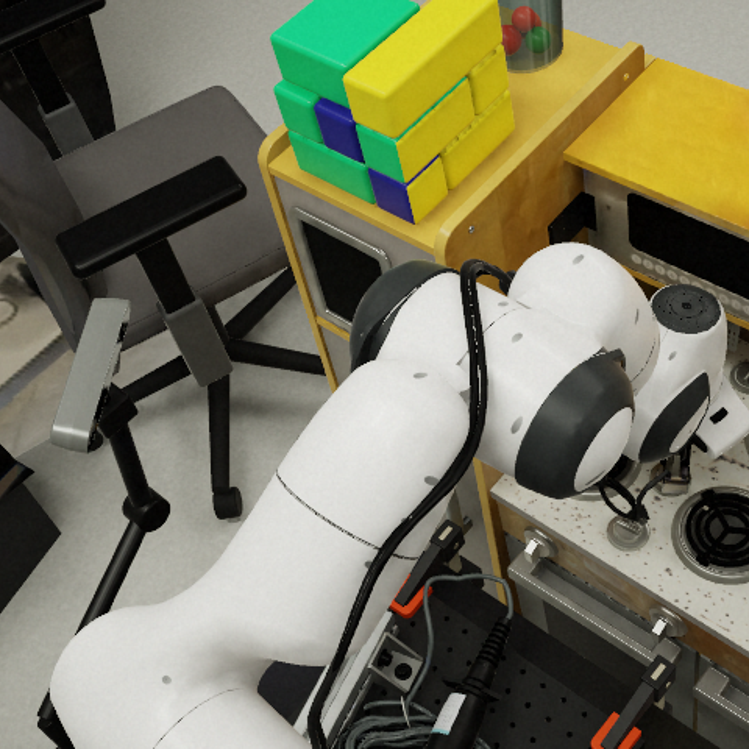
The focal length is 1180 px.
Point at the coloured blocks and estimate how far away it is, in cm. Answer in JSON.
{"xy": [345, 89], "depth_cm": 110.0}
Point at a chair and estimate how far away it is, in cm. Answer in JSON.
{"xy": [178, 228], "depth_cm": 165.0}
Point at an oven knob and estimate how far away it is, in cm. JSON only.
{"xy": [532, 553], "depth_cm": 149.9}
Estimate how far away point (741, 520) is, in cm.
141.6
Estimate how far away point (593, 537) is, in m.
1.44
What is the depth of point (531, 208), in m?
1.27
